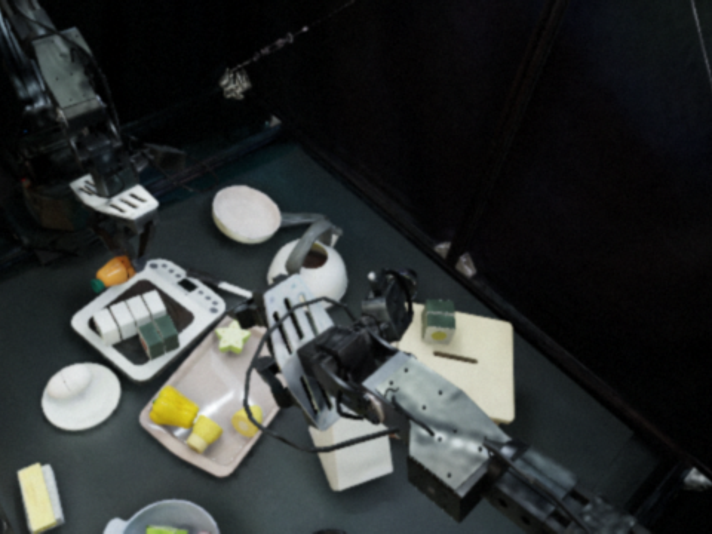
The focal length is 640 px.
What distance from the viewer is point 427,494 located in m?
0.444

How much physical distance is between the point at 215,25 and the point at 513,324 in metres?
0.763

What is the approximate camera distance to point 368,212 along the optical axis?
114.5 cm

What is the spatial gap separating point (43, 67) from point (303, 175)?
53.2cm

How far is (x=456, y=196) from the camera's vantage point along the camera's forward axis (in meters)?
1.014

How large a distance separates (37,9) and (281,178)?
1.662ft

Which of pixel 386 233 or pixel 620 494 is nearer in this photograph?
pixel 620 494

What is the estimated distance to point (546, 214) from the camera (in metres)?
0.901

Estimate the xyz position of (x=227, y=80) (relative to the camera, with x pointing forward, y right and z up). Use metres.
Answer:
(1.279, -0.258, 0.374)

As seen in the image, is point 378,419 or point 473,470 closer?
point 473,470

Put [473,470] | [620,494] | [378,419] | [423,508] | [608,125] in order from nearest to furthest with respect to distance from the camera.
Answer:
[473,470] < [378,419] < [608,125] < [423,508] < [620,494]

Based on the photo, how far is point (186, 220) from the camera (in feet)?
3.527

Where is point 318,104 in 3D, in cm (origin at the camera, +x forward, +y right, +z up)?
(116.2, -6.9, 29.4)

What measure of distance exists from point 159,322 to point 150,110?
534 mm

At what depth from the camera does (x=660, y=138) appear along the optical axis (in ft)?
2.406

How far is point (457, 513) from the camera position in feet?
1.395

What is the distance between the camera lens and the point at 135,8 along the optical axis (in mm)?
1042
